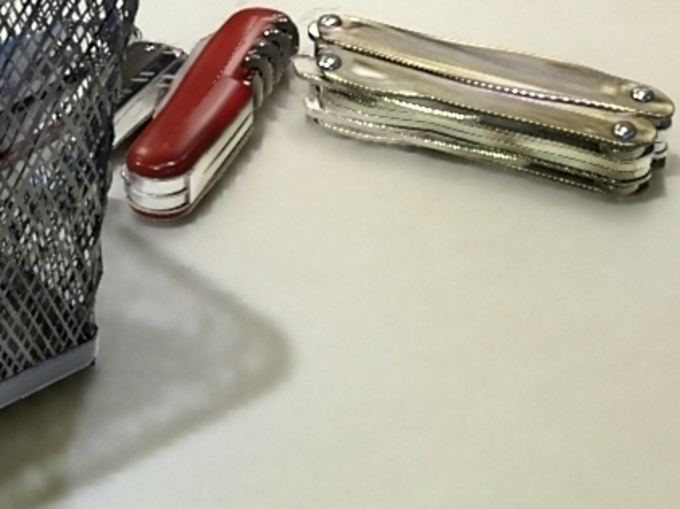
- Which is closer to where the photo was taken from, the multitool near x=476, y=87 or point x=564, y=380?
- Point x=564, y=380
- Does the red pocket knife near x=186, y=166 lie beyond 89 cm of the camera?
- No
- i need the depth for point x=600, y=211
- 49.7 cm
